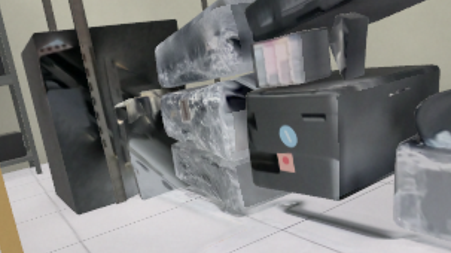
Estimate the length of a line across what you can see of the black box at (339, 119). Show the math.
True size ~ 34.3 cm
Endpoints: (333, 199), (349, 13)
Size in the image = sqrt((349 - 333)**2 + (199 - 13)**2) = 187 px
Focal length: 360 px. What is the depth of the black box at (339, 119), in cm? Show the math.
Distance from the camera = focal length * true size / size in the image = 360 * 34.3 / 187 = 66.0 cm
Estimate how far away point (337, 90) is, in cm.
64.8
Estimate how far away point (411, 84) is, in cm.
75.8
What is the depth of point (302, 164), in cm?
75.4
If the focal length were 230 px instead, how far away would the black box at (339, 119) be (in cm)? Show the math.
Distance from the camera = focal length * true size / size in the image = 230 * 34.3 / 187 = 42.2 cm
